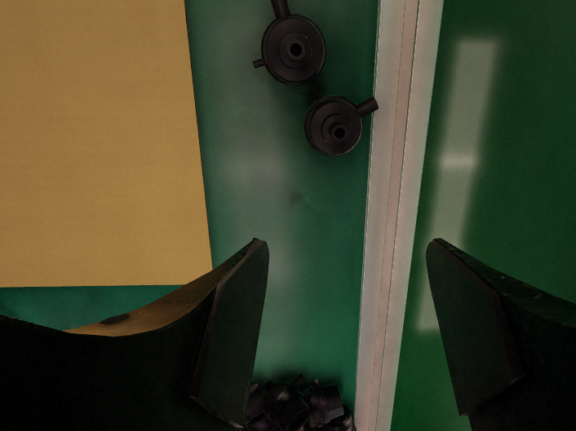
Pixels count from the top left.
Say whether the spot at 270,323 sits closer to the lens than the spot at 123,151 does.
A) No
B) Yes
A)
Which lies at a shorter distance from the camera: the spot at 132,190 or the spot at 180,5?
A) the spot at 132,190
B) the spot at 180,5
B)
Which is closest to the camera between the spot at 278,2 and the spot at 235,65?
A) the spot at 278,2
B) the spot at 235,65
A)
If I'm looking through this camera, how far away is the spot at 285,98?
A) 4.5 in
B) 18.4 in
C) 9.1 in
C)
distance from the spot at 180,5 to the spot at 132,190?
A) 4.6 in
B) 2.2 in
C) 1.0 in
A)
